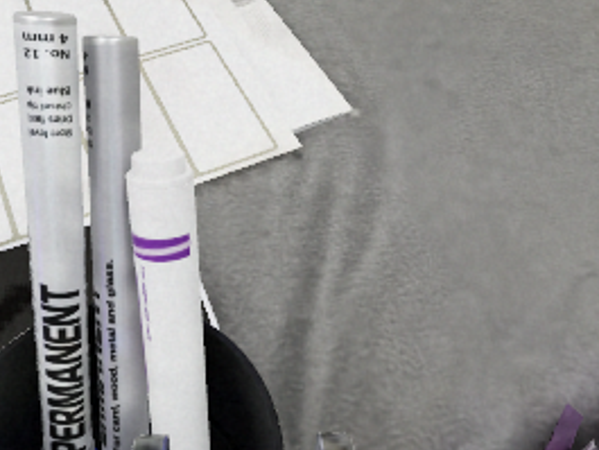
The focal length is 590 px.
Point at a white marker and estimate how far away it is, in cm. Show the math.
Location: (184, 367)
Edge pixels: (140, 322), (201, 319)
Apparent span = √((201 − 140)² + (322 − 319)²) = 61 px
Real span ≈ 1.5 cm
Distance from the camera = focal length × real span ÷ apparent span = 590 × 1.5 ÷ 61 = 14.5 cm
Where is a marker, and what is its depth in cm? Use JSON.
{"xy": [68, 331], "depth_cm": 14.4}
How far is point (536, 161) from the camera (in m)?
0.35
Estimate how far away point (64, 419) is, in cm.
15.2
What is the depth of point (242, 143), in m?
0.35
